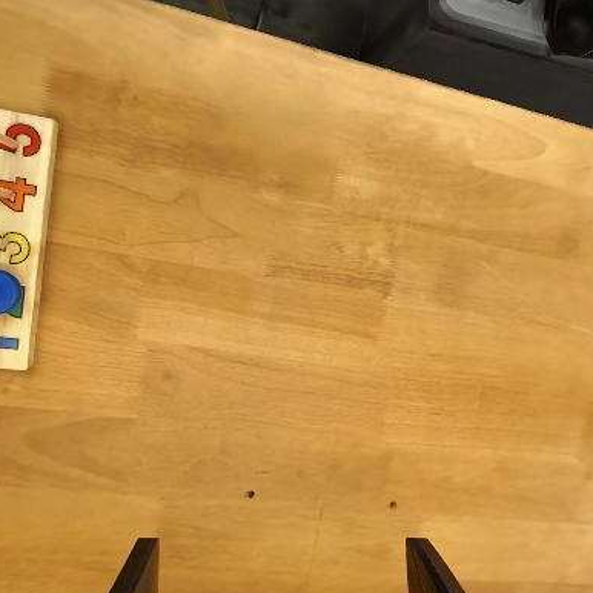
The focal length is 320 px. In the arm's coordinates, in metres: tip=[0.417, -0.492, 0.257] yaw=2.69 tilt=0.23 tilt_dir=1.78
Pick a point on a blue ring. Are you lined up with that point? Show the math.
Blue ring: pixel (2, 298)
Where the gripper would land: (242, 359)
Gap right in the image ~ -0.197 m
Gap up in the image ~ 0.068 m
Image right, in the arm's axes = (cos(yaw), sin(yaw)) = (cos(2.69), sin(2.69)) = (-0.900, 0.436)
Image up, in the arm's axes = (-sin(yaw), cos(yaw)) = (-0.436, -0.900)
Move = gap right * image right + gap up * image up = -0.197 * (-0.900, 0.436) + 0.068 * (-0.436, -0.900) = (0.148, -0.147) m
Target = tip + move = (0.417, -0.492) + (0.148, -0.147) = (0.565, -0.639) m
Length of the move = sqrt(0.148**2 + (-0.147)**2) = 0.209 m
Lined up (within 0.02 m)? 0.209 >= 0.02, so no
